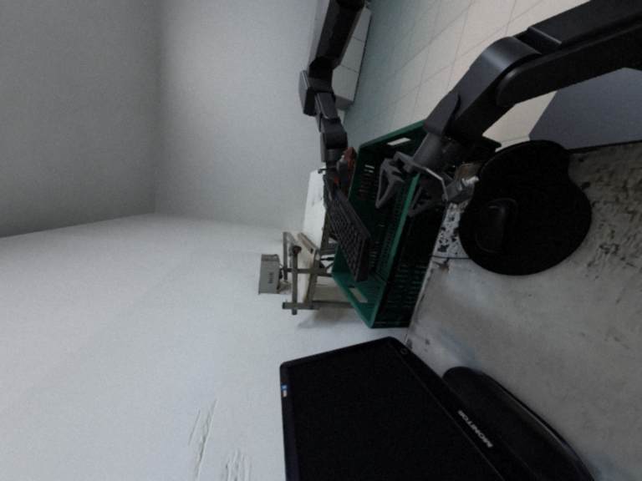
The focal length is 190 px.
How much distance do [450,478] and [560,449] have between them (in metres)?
0.162

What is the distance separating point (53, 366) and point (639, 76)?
194.7 cm

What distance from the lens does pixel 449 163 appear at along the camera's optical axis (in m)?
0.311

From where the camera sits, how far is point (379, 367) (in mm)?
437

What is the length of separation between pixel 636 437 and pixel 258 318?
3.466 feet

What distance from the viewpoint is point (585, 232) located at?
28.0 cm

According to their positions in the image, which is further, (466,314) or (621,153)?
(466,314)

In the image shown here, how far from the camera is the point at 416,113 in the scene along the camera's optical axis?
1.762 metres

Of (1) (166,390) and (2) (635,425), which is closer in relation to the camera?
(2) (635,425)

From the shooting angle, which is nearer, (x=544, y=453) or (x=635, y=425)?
(x=635, y=425)

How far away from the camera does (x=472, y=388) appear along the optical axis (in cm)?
37.9

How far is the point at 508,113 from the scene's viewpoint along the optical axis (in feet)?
3.506

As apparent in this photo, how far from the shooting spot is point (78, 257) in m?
1.277

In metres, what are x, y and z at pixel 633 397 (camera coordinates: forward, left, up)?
(0.234, -0.376, -0.189)

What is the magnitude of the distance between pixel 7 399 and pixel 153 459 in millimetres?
441

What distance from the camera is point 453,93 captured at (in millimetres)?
276

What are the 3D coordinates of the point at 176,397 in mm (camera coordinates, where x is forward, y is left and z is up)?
(578, 429, -469)
